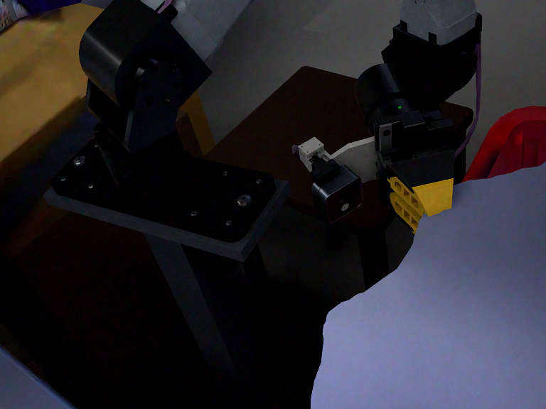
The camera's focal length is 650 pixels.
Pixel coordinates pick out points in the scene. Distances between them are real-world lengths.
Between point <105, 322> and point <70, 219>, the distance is 245 millimeters.
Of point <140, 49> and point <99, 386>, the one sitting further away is point <99, 386>.
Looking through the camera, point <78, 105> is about 1107 millimeters away.
